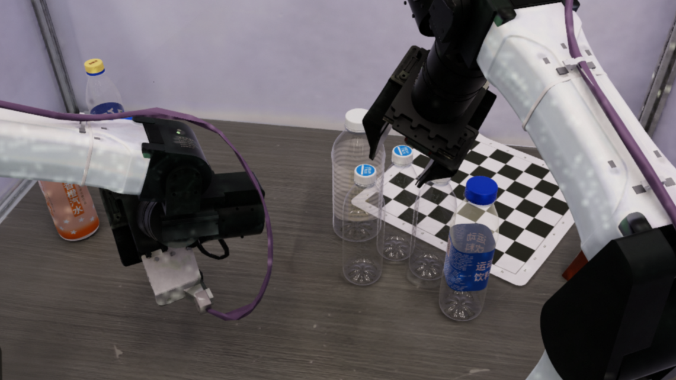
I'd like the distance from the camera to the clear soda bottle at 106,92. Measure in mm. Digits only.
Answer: 1054
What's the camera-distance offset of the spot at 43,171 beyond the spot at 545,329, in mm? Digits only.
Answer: 121
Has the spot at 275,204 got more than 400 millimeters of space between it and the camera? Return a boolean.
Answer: true
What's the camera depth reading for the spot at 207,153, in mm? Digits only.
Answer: 1231
